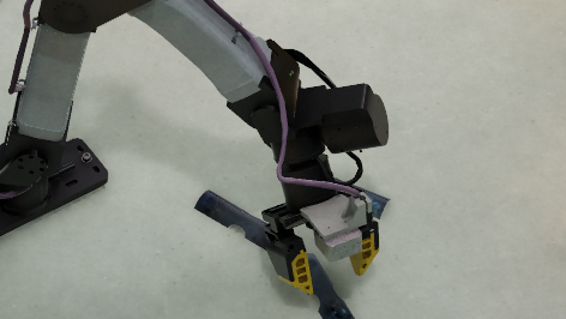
Question: If I'm looking through this camera, how far away is the housing near <330, 302>? Tell me briefly.
Answer: The range from the camera to the housing near <330, 302> is 2.98 metres.

Question: How far off is the housing near <330, 302> from the point at <53, 148>? Tell me briefly.
Answer: The straight-line distance between the point at <53, 148> and the housing near <330, 302> is 0.35 metres.

Question: how far away is the point at <42, 170> from the point at <287, 167>
Tell me briefly.
Answer: The distance of the point at <287, 167> from the point at <42, 170> is about 0.27 metres.

Question: does the point at <53, 148> sit further than 1 metre away from the lens
Answer: Yes

